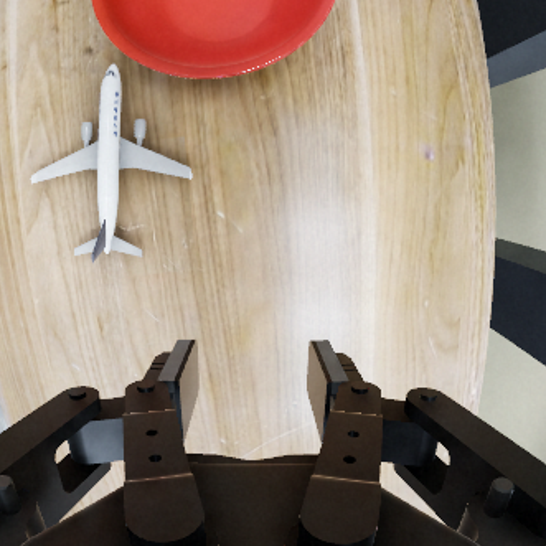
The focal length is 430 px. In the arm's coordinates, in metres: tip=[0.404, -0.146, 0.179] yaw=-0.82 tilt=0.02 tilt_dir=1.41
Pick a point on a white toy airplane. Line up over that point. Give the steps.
White toy airplane: at (108, 159)
Spot straight below the gripper: (255, 273)
Error right in the picture ≈ -0.105 m
Error up in the picture ≈ 0.088 m
Picture right, in the arm's axes = (cos(yaw), sin(yaw)) = (cos(-0.82), sin(-0.82)) = (0.682, -0.731)
Picture up, in the arm's axes = (-sin(yaw), cos(yaw)) = (0.731, 0.682)
Move = error right * picture right + error up * picture up = -0.105 * (0.682, -0.731) + 0.088 * (0.731, 0.682) = (-0.007, 0.137) m
Goal = tip + move = (0.404, -0.146) + (-0.007, 0.137) = (0.397, -0.009) m
Length of the move = sqrt((-0.007)^2 + 0.137^2) = 0.137 m
Already lined up (within 0.02 m)? 0.137 >= 0.02, so no
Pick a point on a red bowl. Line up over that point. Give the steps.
Red bowl: at (226, 15)
Spot straight below the gripper: (255, 273)
Error right in the picture ≈ -0.022 m
Error up in the picture ≈ 0.198 m
Picture right, in the arm's axes = (cos(yaw), sin(yaw)) = (cos(-0.82), sin(-0.82)) = (0.682, -0.731)
Picture up, in the arm's axes = (-sin(yaw), cos(yaw)) = (0.731, 0.682)
Move = error right * picture right + error up * picture up = -0.022 * (0.682, -0.731) + 0.198 * (0.731, 0.682) = (0.130, 0.151) m
Goal = tip + move = (0.404, -0.146) + (0.130, 0.151) = (0.534, 0.005) m
Length of the move = sqrt(0.130^2 + 0.151^2) = 0.199 m
Already lined up (within 0.02 m)? 0.199 >= 0.02, so no
